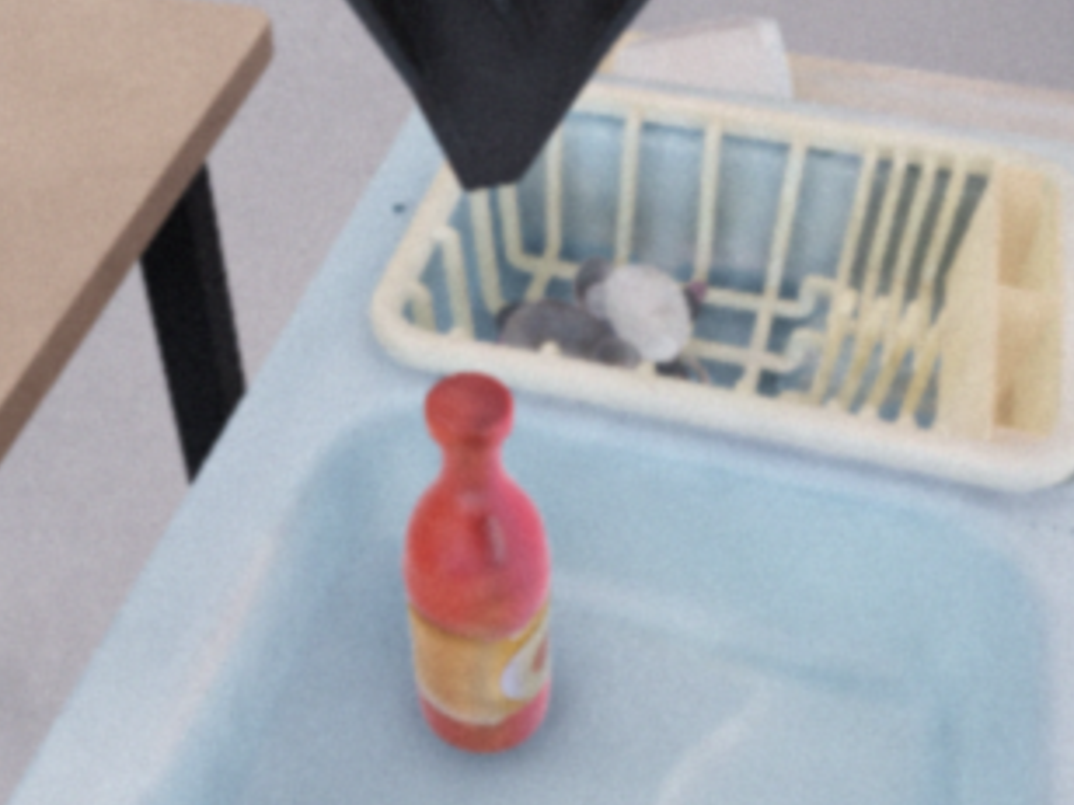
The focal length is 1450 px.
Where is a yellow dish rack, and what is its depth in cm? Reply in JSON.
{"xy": [1023, 367], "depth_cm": 41.2}
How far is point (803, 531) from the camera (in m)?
0.36
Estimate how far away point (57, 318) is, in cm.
56.8
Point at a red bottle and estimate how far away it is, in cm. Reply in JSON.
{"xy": [475, 688], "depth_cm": 33.5}
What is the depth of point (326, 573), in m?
0.38
